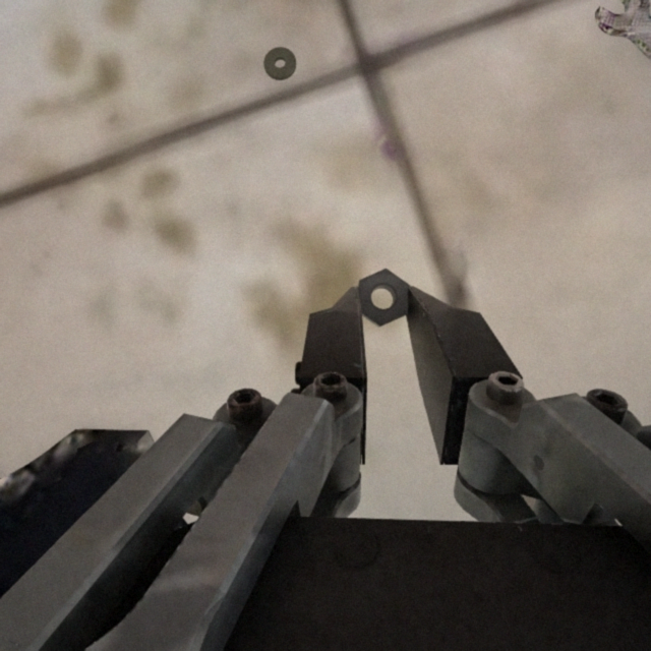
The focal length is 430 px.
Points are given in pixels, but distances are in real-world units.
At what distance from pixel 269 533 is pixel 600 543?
0.110 feet

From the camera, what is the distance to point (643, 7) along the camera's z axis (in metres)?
0.20

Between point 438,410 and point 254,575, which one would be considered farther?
point 438,410

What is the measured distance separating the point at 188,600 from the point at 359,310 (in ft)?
0.24

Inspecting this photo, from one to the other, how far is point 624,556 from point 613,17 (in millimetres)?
255

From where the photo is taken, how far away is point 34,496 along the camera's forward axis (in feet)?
0.65

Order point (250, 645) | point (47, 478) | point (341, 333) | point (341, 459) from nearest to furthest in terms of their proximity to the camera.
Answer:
1. point (250, 645)
2. point (341, 459)
3. point (341, 333)
4. point (47, 478)

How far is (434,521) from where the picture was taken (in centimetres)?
4.6

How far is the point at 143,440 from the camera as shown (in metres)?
0.20

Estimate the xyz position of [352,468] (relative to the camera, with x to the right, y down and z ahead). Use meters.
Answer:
(0.004, 0.023, 0.070)

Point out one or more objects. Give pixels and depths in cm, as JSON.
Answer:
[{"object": "hex nut", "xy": [399, 306], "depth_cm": 12.4}, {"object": "washer", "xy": [269, 64], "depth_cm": 20.8}]

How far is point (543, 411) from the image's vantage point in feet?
0.17

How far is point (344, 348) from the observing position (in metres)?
0.08

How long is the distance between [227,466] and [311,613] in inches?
0.83

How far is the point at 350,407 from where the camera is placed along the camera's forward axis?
0.06 m

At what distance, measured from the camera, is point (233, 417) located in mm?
61

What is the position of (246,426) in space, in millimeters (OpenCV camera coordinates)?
(-11, 15, 61)

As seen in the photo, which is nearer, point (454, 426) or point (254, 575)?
point (254, 575)
